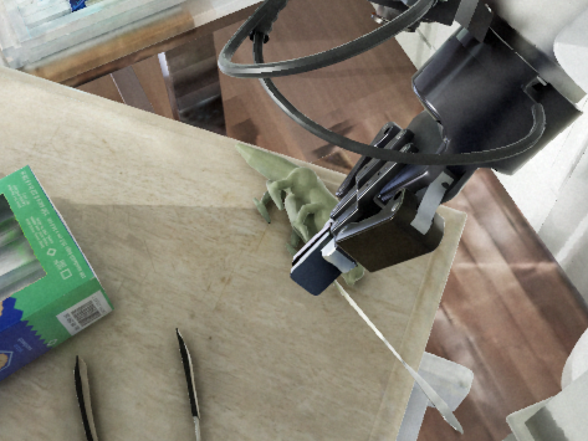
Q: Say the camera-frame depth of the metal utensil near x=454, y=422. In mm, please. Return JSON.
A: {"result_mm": 472}
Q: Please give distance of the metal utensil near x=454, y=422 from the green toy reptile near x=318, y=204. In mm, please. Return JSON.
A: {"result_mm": 222}
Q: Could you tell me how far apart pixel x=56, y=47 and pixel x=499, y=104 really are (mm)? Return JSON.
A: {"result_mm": 706}
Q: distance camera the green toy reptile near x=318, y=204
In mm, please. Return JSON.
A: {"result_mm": 624}
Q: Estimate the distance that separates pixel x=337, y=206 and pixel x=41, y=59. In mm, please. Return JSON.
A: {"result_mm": 626}
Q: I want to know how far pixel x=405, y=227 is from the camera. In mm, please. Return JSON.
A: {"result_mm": 351}
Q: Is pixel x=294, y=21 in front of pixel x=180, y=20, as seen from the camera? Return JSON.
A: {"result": false}
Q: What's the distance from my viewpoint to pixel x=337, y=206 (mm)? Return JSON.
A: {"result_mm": 430}
